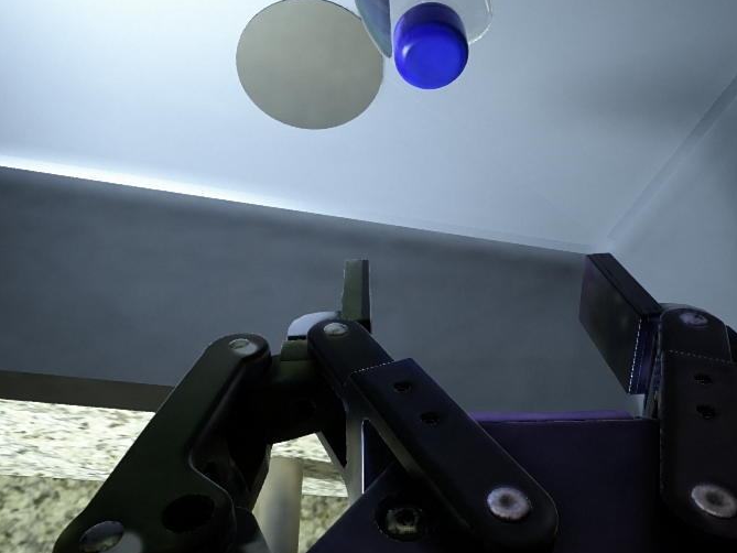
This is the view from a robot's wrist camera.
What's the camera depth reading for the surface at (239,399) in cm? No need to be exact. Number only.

11

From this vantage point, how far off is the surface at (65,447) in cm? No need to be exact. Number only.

46

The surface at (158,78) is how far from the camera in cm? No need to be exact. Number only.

44

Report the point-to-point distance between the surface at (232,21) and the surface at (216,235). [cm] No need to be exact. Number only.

18

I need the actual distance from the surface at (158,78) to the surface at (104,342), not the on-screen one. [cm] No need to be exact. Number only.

20

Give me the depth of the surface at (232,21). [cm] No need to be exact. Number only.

41

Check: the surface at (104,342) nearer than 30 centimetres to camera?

no

